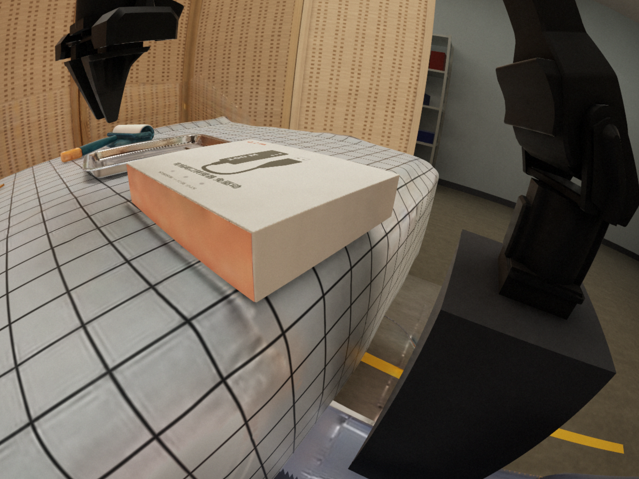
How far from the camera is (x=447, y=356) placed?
15.8cm

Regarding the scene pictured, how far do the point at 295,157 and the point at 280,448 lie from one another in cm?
26.4

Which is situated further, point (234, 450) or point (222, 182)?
point (222, 182)

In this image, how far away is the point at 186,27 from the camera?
0.854 m

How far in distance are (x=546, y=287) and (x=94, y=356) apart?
25.7 centimetres

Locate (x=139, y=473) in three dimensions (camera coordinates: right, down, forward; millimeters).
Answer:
(-80, 104, 75)

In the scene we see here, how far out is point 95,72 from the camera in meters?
0.149

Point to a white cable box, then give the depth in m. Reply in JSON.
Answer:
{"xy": [265, 208], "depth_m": 0.144}

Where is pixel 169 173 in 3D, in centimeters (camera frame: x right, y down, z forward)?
(-11.5, -5.0, 19.0)

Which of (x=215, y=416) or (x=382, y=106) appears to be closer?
(x=215, y=416)

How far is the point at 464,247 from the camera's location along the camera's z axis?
8.71 inches

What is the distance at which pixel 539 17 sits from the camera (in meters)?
0.082

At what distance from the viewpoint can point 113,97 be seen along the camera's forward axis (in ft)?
0.599

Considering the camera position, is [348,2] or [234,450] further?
[348,2]

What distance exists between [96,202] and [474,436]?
433 mm

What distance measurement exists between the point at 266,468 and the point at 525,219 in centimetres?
27.6

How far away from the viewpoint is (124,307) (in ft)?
0.401

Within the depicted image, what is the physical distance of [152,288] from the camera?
139mm
